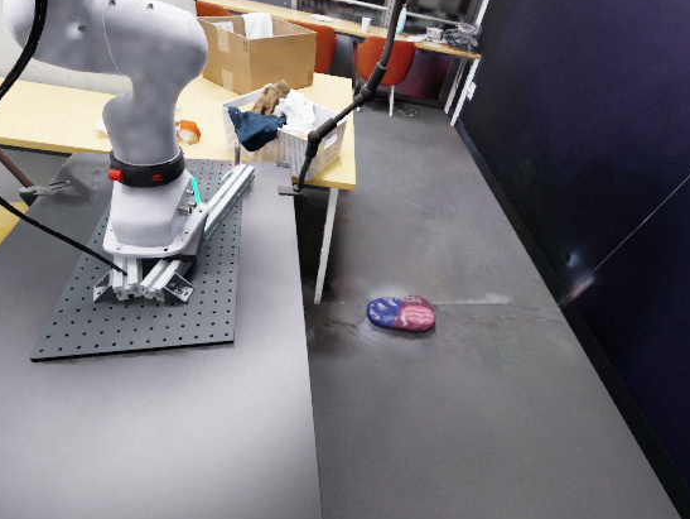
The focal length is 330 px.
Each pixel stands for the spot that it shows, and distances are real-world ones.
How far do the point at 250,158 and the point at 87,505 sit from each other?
3.397 feet

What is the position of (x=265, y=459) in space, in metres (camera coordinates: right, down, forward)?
(-0.117, 0.293, 0.506)

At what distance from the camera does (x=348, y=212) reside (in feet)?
7.62

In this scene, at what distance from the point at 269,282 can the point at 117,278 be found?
0.27 m

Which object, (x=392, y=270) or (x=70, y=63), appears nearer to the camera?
(x=70, y=63)

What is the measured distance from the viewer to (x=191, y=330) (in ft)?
2.02

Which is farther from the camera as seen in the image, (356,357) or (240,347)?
(356,357)

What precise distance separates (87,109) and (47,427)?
1.28 m

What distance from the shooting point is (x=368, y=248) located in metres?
2.10

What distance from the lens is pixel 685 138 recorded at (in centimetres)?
134.4

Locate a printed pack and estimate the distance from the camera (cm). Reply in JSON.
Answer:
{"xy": [409, 313], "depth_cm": 168.3}

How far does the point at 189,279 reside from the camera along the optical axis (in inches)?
27.19

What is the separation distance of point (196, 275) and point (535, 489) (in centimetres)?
145.1

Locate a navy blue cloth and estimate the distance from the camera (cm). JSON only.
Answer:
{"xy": [261, 130], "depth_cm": 105.5}

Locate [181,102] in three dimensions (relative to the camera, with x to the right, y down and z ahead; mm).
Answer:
(-726, -696, 1457)

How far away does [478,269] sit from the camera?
210.7 cm

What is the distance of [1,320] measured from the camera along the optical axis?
592 millimetres

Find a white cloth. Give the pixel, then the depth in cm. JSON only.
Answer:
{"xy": [288, 107], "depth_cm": 119.8}

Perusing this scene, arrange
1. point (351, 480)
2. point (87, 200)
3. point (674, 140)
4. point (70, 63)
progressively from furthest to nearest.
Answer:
point (674, 140)
point (351, 480)
point (87, 200)
point (70, 63)

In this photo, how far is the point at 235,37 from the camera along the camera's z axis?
143.5cm
